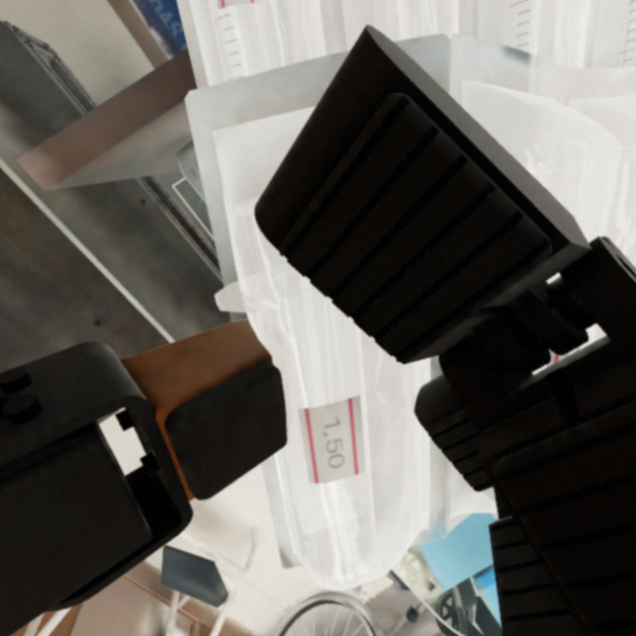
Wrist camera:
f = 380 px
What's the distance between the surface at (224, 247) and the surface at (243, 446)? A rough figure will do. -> That's roughly 4 cm.
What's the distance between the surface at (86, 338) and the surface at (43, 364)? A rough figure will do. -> That's roughly 74 cm.
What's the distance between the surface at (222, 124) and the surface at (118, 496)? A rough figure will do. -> That's roughly 7 cm.
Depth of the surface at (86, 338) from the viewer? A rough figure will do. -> Depth: 72 cm.
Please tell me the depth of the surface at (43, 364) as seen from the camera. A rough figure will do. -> Roughly 7 cm.
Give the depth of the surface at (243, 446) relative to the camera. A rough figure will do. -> It's roughly 8 cm from the lens.
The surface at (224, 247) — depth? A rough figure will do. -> Roughly 9 cm from the viewpoint.
